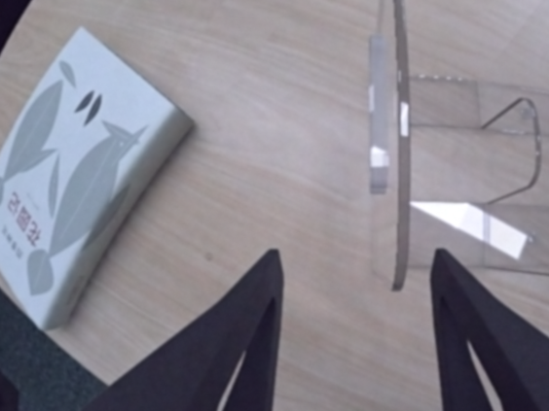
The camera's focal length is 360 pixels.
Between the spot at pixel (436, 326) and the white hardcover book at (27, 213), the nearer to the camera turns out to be the spot at pixel (436, 326).
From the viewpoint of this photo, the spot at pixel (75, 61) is 0.260 meters away.
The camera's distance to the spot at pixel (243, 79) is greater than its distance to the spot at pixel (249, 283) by 0.177 meters.
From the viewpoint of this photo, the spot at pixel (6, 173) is 0.268 meters away.
